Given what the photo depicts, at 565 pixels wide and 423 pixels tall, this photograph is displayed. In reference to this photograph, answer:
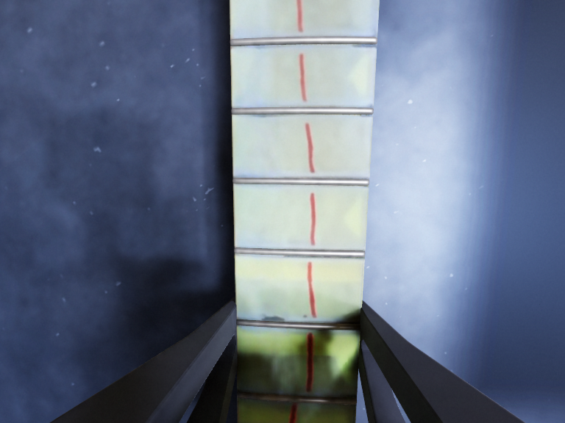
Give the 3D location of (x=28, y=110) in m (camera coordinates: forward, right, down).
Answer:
(0.140, -0.133, -0.053)

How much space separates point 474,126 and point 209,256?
144mm

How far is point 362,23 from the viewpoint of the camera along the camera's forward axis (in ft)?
0.29

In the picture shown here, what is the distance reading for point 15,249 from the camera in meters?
0.14

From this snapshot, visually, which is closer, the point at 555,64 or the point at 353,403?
the point at 353,403

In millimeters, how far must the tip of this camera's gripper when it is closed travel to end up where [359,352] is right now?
28

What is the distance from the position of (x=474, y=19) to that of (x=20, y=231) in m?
0.25

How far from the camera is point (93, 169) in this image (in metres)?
0.14

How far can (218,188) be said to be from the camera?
136 mm

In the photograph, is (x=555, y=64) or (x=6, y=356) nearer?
(x=555, y=64)

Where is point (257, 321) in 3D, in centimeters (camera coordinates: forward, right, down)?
(9.9, -0.9, 4.1)

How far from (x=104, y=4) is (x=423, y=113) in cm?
16.7

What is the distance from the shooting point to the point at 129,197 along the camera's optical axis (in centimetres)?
13.9

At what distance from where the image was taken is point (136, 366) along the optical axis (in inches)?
5.70

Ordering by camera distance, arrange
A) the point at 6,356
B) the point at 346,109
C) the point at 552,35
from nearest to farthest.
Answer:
the point at 346,109 < the point at 552,35 < the point at 6,356

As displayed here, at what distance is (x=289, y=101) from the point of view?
0.09m

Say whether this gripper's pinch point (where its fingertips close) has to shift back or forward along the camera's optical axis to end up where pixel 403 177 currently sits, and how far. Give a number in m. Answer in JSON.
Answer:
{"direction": "forward", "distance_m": 0.019}

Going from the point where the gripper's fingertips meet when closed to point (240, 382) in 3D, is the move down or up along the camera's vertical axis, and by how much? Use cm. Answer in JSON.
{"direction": "down", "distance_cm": 2.5}

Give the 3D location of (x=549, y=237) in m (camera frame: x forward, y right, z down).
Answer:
(0.128, 0.128, 0.012)

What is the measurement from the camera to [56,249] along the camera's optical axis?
14.4 cm

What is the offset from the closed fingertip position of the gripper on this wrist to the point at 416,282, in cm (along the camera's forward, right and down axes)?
(2.1, 6.0, -0.6)

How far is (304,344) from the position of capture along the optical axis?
99 millimetres

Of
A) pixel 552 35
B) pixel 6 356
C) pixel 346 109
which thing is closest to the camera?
pixel 346 109

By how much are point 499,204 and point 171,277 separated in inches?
6.59

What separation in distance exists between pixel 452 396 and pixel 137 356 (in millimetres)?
150

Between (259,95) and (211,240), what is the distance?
0.253 ft

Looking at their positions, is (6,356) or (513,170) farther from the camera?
(6,356)
